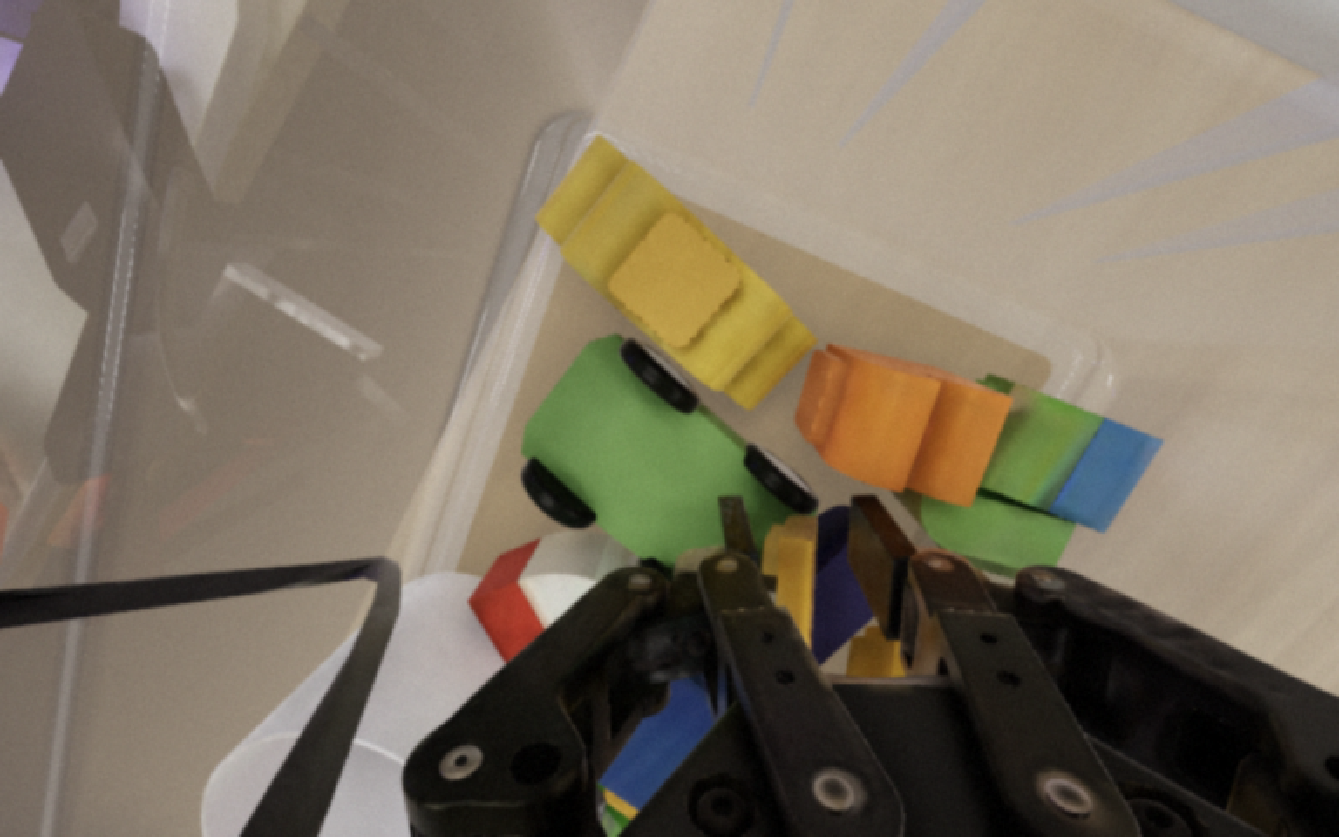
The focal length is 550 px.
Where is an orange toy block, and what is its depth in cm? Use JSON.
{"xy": [947, 442], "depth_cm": 15.0}
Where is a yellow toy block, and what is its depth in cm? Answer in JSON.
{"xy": [686, 302], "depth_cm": 14.6}
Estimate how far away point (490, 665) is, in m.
0.183
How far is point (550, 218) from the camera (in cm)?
16.7
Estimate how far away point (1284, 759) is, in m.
0.070
